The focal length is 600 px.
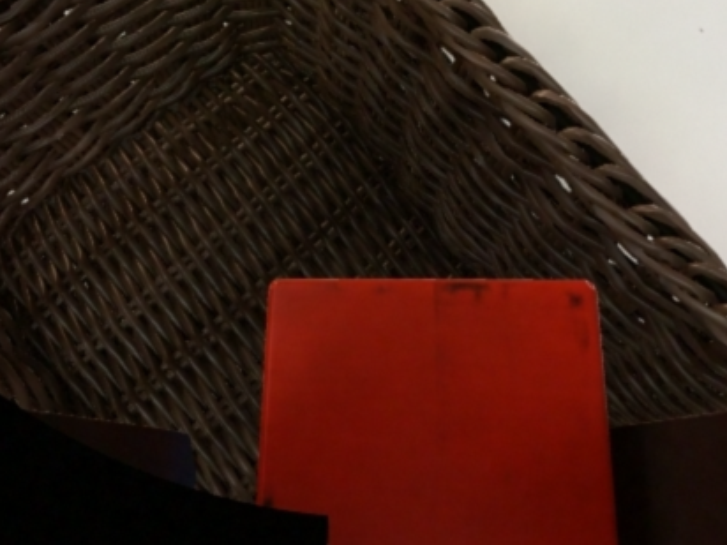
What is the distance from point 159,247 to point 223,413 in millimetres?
59

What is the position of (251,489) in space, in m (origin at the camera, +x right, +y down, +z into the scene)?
(-0.034, 0.066, 0.186)

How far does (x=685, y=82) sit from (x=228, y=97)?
0.19m

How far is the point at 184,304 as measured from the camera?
0.644 ft

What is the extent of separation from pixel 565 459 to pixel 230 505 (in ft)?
0.25

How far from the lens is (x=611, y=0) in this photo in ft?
0.87

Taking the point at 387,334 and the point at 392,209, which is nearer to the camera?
the point at 387,334

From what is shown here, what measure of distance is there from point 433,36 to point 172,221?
10.5 cm

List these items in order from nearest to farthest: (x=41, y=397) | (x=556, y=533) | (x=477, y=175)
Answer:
1. (x=556, y=533)
2. (x=477, y=175)
3. (x=41, y=397)

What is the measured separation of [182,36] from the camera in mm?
204

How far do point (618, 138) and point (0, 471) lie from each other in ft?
0.89

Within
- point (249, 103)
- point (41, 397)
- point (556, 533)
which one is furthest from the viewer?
point (249, 103)

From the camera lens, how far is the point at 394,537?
8.2cm

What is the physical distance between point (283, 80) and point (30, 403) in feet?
0.44

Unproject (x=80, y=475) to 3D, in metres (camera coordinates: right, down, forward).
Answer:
(-0.008, 0.005, 0.016)

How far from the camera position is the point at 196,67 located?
0.704ft

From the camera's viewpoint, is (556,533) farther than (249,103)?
No

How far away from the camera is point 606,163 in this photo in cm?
14.5

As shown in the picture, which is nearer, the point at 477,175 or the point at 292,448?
the point at 292,448

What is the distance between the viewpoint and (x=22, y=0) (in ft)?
0.57

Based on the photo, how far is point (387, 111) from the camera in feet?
0.63

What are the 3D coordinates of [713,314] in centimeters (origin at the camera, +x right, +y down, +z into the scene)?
(8.0, 1.0, 13.5)

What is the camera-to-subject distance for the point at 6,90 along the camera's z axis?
0.19m
